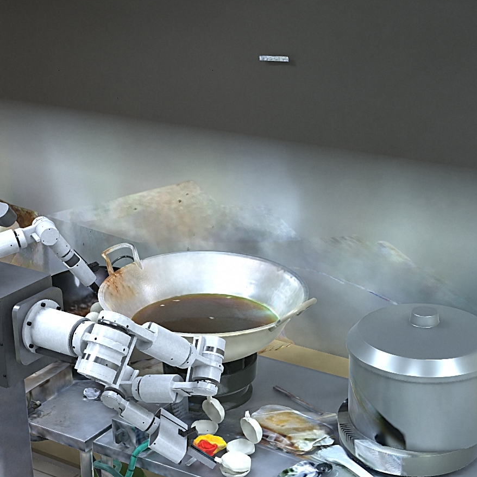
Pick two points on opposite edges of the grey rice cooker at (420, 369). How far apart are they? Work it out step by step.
True size ≈ 45.9 cm
Edge pixels: (408, 476), (428, 303)
Size in the image = √((428 - 408)² + (476 - 303)²) = 174 px
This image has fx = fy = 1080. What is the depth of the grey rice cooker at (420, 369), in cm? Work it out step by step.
Distance = focal length × true size / size in the image = 1080 × 45.9 / 174 = 284.9 cm
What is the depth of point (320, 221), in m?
3.458
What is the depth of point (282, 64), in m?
3.362
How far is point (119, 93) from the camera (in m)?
3.747
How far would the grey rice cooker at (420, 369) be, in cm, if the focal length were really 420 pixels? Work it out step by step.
Distance = focal length × true size / size in the image = 420 × 45.9 / 174 = 110.8 cm
